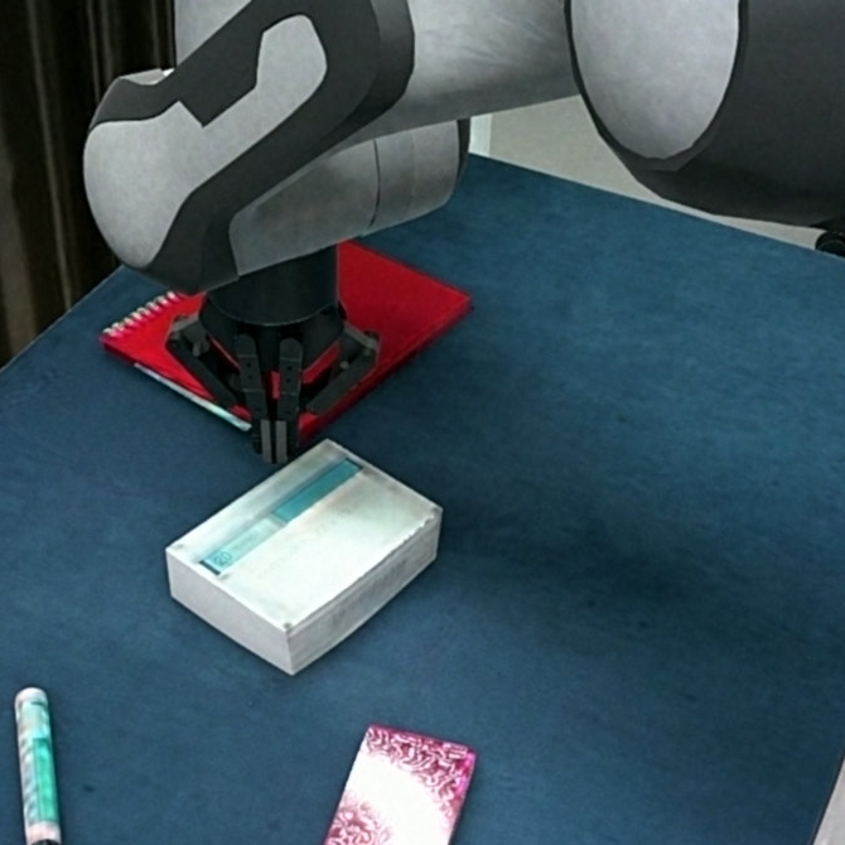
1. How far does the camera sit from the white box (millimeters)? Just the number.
923
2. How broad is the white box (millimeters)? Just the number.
143
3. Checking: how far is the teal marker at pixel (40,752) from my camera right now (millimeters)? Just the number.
845
